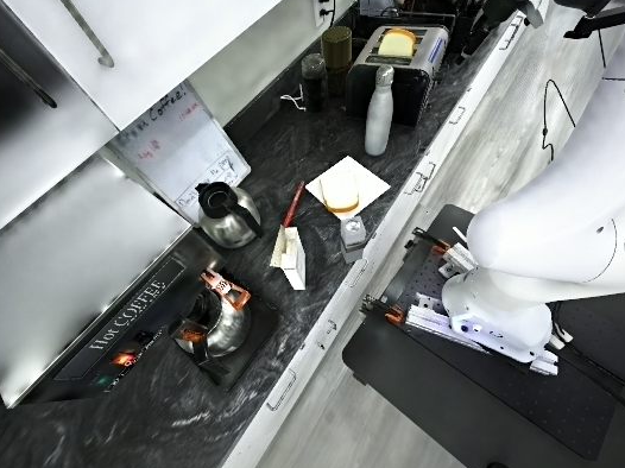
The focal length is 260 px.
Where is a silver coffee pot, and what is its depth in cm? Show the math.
Pixel: (231, 228)
Edges: (217, 181), (238, 248)
Size in pixels = √((238 − 217)² + (248 − 181)²) = 70 px
True size ≈ 19.6 cm
Distance = focal length × true size / size in pixels = 260 × 19.6 / 70 = 72.8 cm
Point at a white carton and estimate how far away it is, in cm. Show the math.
Pixel: (289, 239)
Edges: (287, 228), (287, 279)
Size in pixels = 279 − 228 = 51 px
True size ≈ 11.7 cm
Distance = focal length × true size / size in pixels = 260 × 11.7 / 51 = 59.6 cm
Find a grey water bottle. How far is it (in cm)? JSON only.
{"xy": [373, 121], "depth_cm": 73.8}
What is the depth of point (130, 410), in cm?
61.3
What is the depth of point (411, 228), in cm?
163.2
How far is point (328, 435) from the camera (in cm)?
121.0
